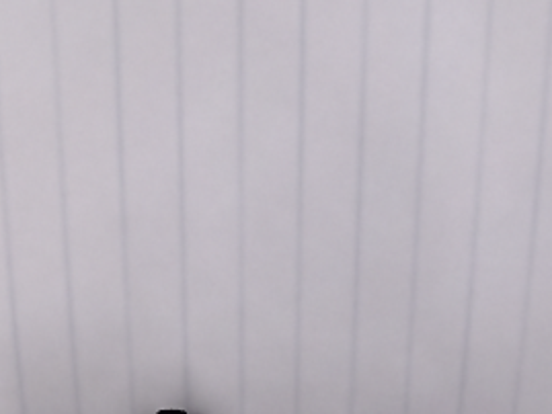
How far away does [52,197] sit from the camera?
0.485 ft

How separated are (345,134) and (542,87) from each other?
0.027m

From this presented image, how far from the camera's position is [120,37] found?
0.464 ft

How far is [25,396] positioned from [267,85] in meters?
0.059

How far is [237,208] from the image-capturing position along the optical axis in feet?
0.485

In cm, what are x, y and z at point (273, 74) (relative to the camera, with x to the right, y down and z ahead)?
(0.0, -1.7, 14.3)

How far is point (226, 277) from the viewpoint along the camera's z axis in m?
0.151

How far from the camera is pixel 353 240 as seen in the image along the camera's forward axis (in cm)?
14.9

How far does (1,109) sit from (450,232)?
63 millimetres

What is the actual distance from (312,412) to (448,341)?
23mm

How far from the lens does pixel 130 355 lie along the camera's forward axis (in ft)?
0.510

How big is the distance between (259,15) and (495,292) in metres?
0.051

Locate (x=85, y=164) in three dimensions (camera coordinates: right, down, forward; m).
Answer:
(-0.026, -0.006, 0.146)

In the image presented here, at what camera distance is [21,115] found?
0.144 metres

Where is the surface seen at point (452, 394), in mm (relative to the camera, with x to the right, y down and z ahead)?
(26, 28, 158)

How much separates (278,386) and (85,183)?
0.041 meters

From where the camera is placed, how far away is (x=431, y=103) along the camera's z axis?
0.144 meters

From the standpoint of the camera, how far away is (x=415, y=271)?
5.93 inches
